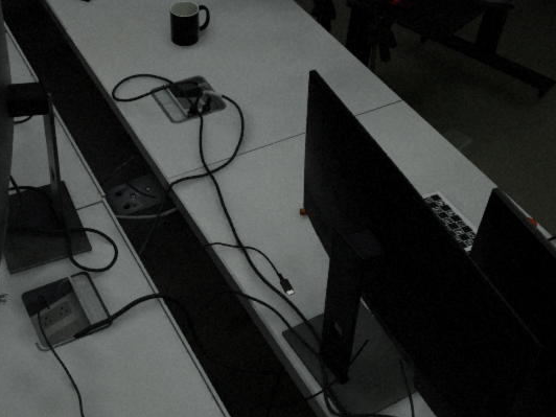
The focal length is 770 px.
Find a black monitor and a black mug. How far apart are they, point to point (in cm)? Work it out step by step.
Black monitor: pixel (414, 287), depth ≈ 112.2 cm
Black mug: pixel (182, 26), depth ≈ 213.5 cm
Gap across the image ≈ 73.7 cm
Depth gap = 213.5 - 112.2 = 101.3 cm
Total distance = sqrt(gap across the image^2 + depth gap^2) = sqrt(73.7^2 + 101.3^2) = 125.3 cm
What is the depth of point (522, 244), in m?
1.034
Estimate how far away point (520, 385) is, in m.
0.977
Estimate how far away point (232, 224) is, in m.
1.692
